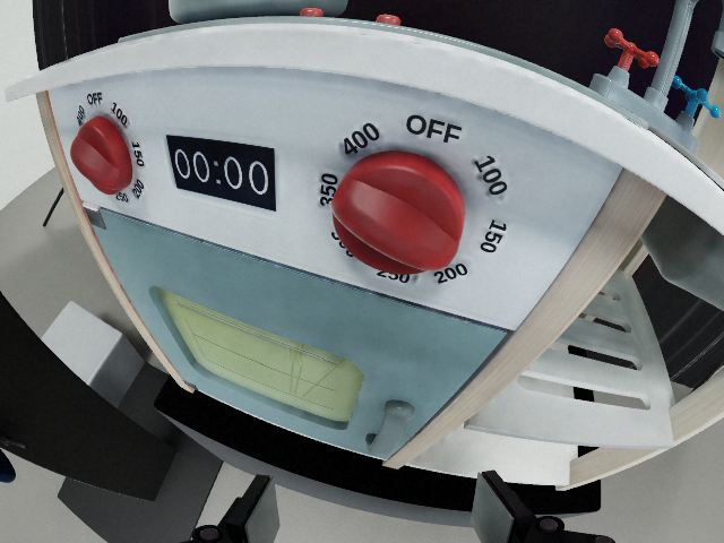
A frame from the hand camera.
Of the red tap handle @ (618, 39) and the red stove knob @ (385, 223), the camera is farther from the red tap handle.
The faucet @ (661, 80) lies at a distance from the red stove knob @ (385, 223) of about 296 mm.
The distance separating the red tap handle @ (618, 39) and the oven door @ (253, 351) is roughly 366 mm.
Along the camera's viewing axis, the oven door @ (253, 351) is 208 mm out.
Given the spot at pixel (246, 309) and the spot at pixel (397, 227), the farther one from the lens is the spot at pixel (246, 309).
The Euclidean distance from the spot at pixel (246, 309) to the spot at pixel (152, 539) measures 782 mm.
By my estimate, the faucet @ (661, 80) is 142 mm from the camera.
